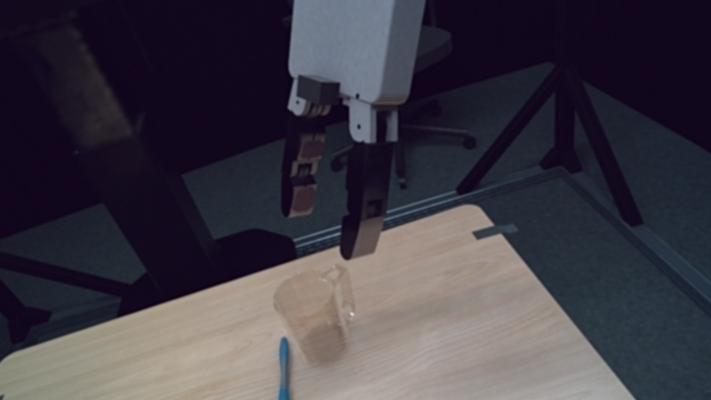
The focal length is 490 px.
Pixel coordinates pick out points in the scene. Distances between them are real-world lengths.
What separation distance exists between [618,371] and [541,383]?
0.804 m

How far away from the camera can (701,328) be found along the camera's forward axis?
1.224 meters

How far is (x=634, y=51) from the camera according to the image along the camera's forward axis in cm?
197.0

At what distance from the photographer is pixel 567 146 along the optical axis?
5.756 feet

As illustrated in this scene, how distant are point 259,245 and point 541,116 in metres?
1.420

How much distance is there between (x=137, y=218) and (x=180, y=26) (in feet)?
4.740

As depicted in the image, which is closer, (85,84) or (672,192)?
(85,84)

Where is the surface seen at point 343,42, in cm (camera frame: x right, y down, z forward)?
(-1.1, -15.0, 46.5)

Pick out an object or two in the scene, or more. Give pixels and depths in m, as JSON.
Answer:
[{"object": "clear cup", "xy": [319, 339], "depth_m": 0.585}]

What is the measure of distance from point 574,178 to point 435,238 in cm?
115.3

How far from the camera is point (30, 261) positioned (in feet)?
5.331

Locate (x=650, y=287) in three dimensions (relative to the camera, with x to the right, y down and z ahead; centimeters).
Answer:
(81.2, 24.1, 135.2)

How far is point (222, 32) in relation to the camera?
228.1 centimetres

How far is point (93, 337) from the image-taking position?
0.753 m

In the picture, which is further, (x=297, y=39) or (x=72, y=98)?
(x=72, y=98)

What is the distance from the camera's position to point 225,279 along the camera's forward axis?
1.288 m

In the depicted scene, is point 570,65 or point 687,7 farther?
point 687,7

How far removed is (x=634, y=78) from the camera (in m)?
2.007
